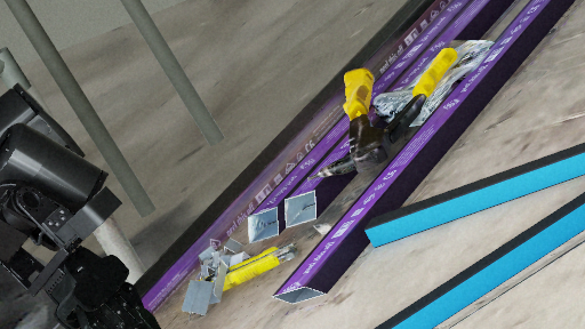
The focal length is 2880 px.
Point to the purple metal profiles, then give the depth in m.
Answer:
(270, 213), 3.549 m

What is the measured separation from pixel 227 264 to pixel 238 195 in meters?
0.179

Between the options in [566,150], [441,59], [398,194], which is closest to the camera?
[566,150]

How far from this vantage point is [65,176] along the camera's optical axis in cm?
325.5

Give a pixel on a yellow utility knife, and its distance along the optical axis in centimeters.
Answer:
[264, 259], 336.5 centimeters

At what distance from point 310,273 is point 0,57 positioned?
1901 mm

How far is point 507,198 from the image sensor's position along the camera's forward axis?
3.122 m

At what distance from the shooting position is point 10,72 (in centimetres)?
499.5

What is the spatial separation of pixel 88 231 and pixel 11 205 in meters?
0.106

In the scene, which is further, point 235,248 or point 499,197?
point 235,248

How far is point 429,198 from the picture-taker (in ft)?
10.485

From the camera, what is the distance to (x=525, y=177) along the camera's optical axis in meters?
3.099

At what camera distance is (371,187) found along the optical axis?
3.347 metres

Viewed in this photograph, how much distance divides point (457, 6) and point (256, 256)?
634 mm

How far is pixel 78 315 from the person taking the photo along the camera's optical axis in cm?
320.2

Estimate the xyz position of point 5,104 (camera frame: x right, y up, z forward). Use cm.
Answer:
(-35.0, 7.3, 350.7)

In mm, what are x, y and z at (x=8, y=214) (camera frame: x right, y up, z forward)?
(-315, -55, 3191)

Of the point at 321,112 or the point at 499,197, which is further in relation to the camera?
the point at 321,112

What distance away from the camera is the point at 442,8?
4013mm
